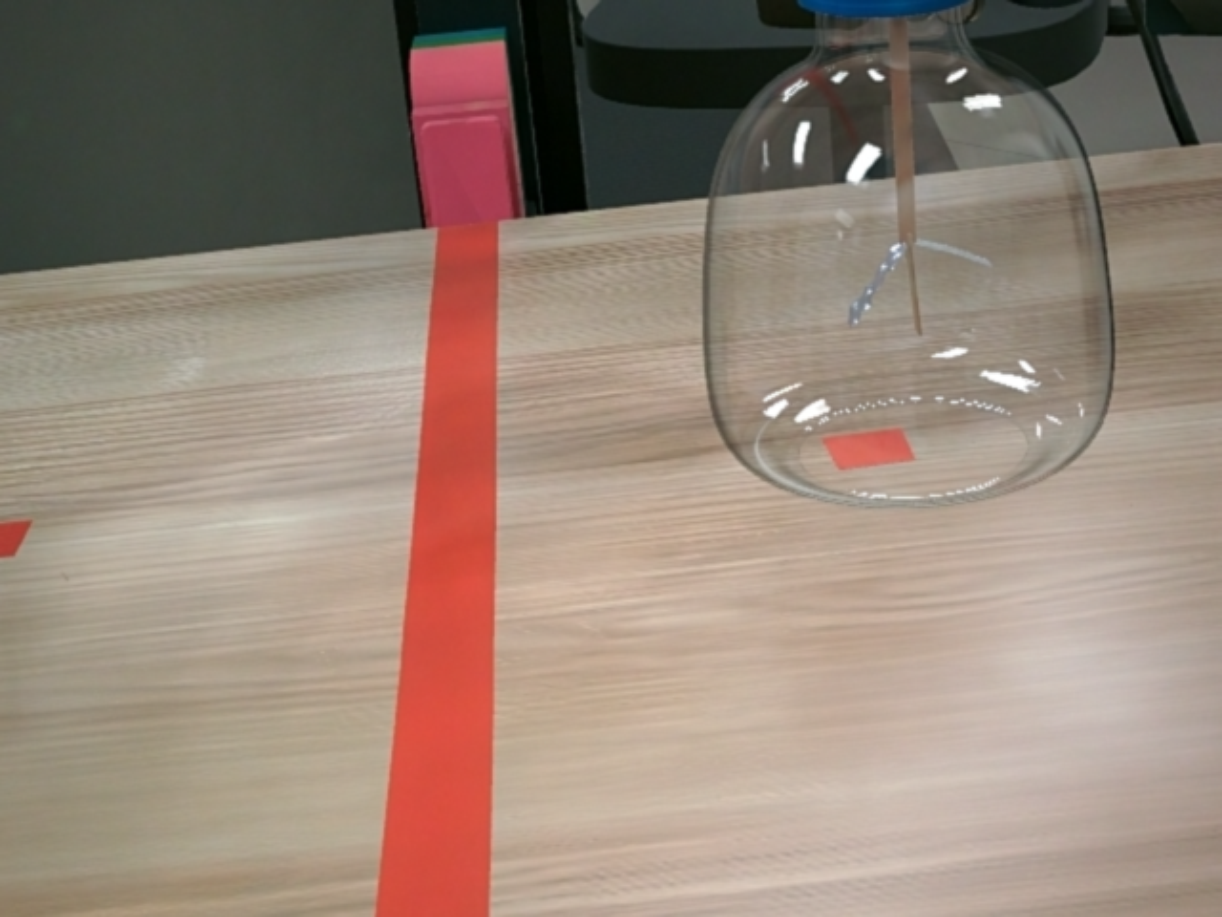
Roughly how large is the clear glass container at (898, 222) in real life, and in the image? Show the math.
True span ≈ 10.8 cm
Edges: (891, 17), (918, 511)
Apparent span = √((918 − 891)² + (511 − 17)²) = 495 px
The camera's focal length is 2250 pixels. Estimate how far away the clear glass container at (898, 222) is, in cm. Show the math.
Distance = focal length × true span ÷ apparent span = 2250 × 10.8 ÷ 495 = 49.1 cm
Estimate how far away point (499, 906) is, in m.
0.39
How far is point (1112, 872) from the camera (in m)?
0.39
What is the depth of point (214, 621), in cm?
50.2
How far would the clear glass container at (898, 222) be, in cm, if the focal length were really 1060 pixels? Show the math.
Distance = focal length × true span ÷ apparent span = 1060 × 10.8 ÷ 495 = 23.1 cm
